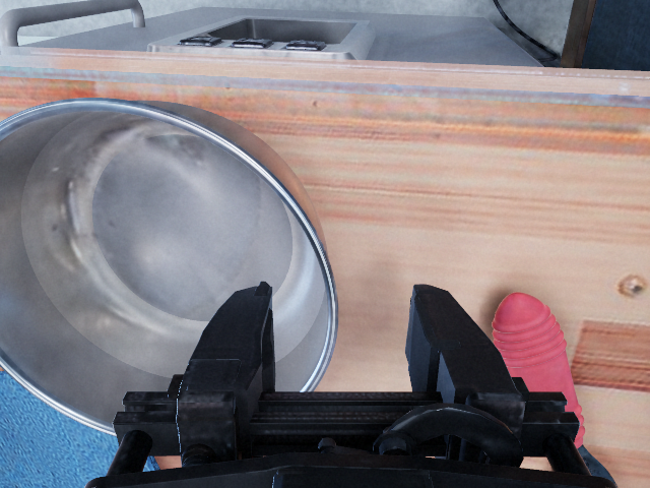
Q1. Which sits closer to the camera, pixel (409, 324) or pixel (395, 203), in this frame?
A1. Pixel (409, 324)

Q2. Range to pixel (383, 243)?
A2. 193 mm

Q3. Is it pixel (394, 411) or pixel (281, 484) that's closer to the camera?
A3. Pixel (281, 484)

